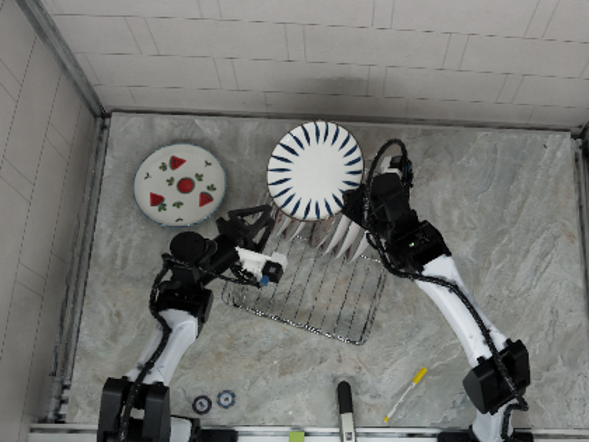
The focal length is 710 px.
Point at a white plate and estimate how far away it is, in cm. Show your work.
Position in the image: (302, 178)
Endpoints: (283, 213), (344, 127)
Size in the image = √((344 - 283)² + (213 - 127)²) = 105 px
Real size ≈ 20.3 cm
Depth = focal length × real size / size in the image = 710 × 20.3 / 105 = 137.3 cm
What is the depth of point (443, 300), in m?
1.104
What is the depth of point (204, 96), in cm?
164.5
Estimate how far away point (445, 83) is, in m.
1.595
